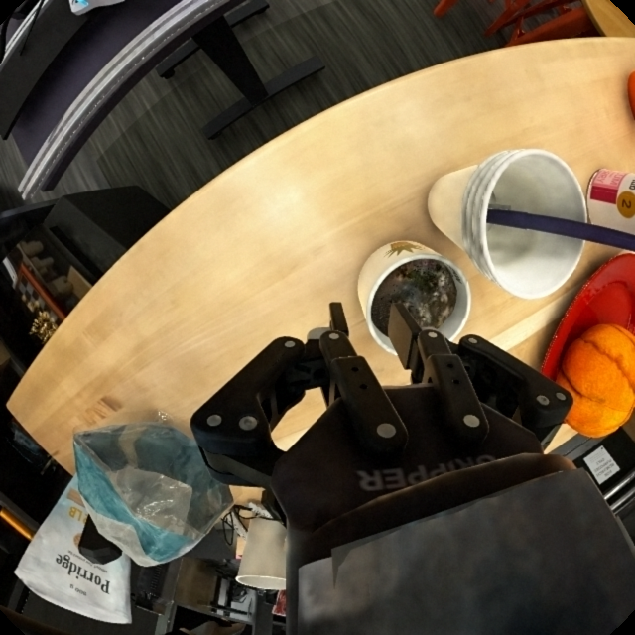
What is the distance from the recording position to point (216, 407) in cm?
8.3

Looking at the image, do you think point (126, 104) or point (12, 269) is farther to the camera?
point (126, 104)

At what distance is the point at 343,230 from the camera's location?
9.08 inches

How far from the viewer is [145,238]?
9.00 inches

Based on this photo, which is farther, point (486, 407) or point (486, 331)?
point (486, 331)

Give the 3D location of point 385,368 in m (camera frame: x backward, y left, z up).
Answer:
(-0.289, -0.068, -0.051)

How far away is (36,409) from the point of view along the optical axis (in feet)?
1.099

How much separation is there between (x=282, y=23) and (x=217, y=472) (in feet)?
4.813

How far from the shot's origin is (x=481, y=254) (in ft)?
0.435

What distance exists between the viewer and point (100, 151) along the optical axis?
101.0cm

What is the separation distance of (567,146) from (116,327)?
0.501 metres

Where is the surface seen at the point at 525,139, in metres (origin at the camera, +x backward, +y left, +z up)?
(-0.189, -0.188, 0.161)

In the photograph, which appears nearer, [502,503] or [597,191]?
[502,503]

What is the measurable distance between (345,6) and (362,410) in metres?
1.503

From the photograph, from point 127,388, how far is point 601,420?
1.804ft

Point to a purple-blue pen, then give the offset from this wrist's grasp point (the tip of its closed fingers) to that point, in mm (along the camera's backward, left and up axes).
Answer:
(495, 215), offset (9, -88, 65)

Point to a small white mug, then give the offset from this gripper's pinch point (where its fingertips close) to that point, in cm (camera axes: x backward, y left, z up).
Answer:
[379, 269], offset (-2.9, -1.5, 3.3)

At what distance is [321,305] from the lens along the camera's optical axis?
259 millimetres

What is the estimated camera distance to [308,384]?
0.122 metres
